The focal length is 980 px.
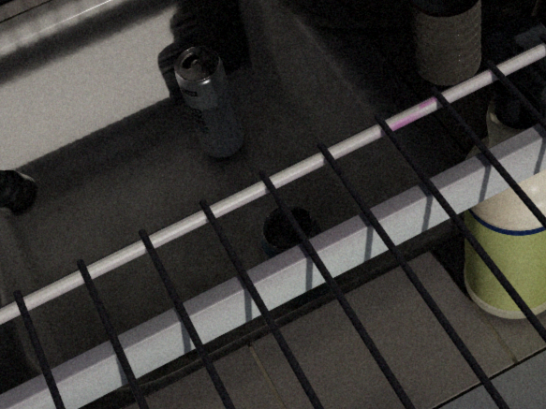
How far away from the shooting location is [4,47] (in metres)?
1.104

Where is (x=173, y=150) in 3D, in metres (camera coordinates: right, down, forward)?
(-0.129, -0.070, 1.277)

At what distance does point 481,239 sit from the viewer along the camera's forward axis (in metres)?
0.627

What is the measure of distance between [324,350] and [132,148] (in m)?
0.641

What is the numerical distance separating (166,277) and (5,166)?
2.990 ft

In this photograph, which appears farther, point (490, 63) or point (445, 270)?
point (445, 270)

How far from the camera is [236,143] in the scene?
48.72 inches

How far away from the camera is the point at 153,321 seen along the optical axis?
1.155 feet

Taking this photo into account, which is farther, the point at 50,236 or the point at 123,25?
the point at 50,236

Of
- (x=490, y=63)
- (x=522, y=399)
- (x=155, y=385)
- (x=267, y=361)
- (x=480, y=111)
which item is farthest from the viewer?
(x=480, y=111)

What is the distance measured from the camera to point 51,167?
124.7cm

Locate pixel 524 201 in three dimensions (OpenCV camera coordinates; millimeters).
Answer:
(90, -1, 349)

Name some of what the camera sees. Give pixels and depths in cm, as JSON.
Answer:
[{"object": "silver can", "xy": [193, 81], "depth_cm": 112.5}]

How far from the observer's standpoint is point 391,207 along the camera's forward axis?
36.4cm

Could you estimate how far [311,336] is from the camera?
2.332 feet

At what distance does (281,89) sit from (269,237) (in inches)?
12.39

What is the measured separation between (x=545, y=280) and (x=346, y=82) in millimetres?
396

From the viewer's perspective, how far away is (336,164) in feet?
1.221
